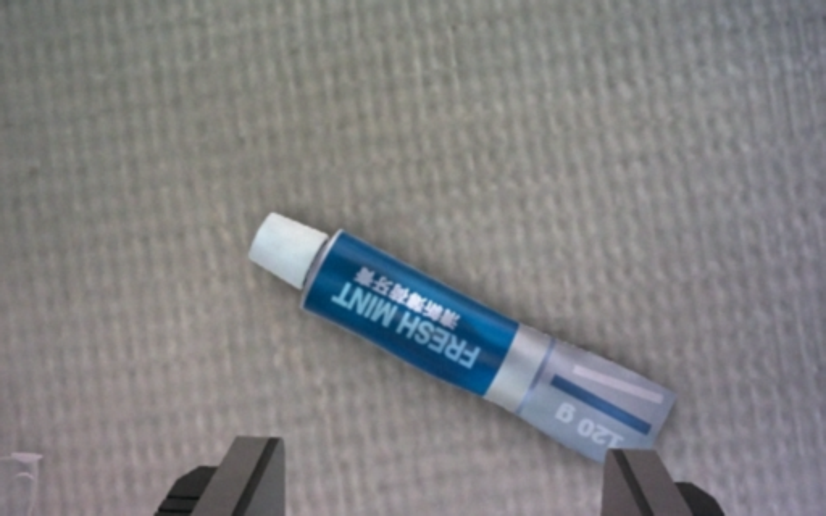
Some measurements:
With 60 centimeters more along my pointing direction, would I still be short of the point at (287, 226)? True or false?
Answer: False.
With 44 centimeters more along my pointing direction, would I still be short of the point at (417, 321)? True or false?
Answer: False.
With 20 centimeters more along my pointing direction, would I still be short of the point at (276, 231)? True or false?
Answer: True.
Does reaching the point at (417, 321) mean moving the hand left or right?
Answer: Left.
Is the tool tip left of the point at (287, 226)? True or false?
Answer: False.
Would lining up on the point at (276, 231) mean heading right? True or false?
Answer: False.
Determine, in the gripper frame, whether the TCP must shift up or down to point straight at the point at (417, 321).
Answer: Down.
